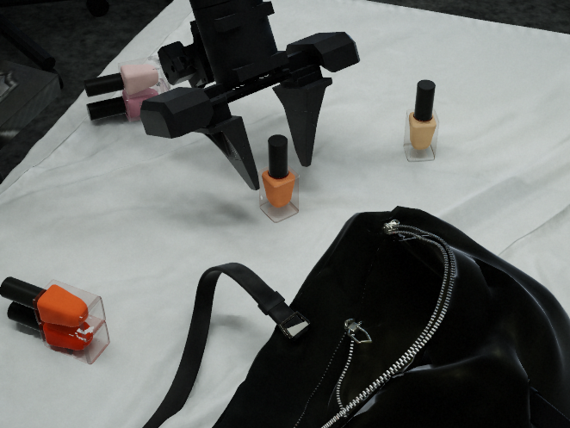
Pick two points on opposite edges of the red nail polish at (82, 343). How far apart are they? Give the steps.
Real size ≈ 5.1 cm
Edges: (43, 345), (110, 342)
Size in the image = sqrt((110 - 43)^2 + (345 - 342)^2) = 67 px
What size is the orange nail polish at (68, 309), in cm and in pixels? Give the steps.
Real size ≈ 5.3 cm
Edges: (34, 297), (103, 323)
Size in the image = sqrt((103 - 34)^2 + (323 - 297)^2) = 74 px
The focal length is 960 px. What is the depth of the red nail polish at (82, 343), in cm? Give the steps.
Depth = focal length * real size / size in the image = 960 * 5.1 / 67 = 73.1 cm
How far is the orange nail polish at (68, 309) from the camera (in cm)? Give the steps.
Depth = focal length * real size / size in the image = 960 * 5.3 / 74 = 68.8 cm
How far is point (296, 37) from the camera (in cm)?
107.6
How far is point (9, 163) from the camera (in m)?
2.170
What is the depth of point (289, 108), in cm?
83.3
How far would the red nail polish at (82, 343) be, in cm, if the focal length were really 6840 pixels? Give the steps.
Depth = focal length * real size / size in the image = 6840 * 5.1 / 67 = 520.7 cm
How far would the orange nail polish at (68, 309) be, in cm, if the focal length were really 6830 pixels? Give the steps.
Depth = focal length * real size / size in the image = 6830 * 5.3 / 74 = 489.2 cm
